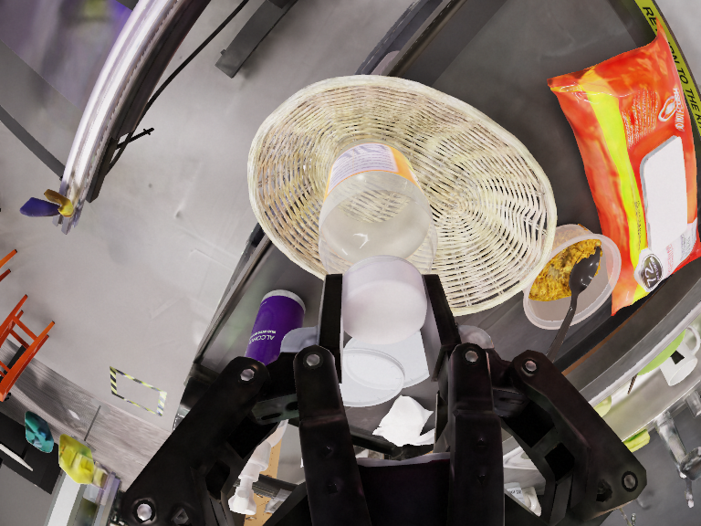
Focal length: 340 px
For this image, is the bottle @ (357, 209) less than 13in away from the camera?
yes
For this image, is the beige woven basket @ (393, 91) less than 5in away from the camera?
no
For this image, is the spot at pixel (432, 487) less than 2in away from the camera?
no
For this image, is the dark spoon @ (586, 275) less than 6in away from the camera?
no
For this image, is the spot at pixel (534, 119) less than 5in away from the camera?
no
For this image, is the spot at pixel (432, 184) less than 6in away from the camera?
no
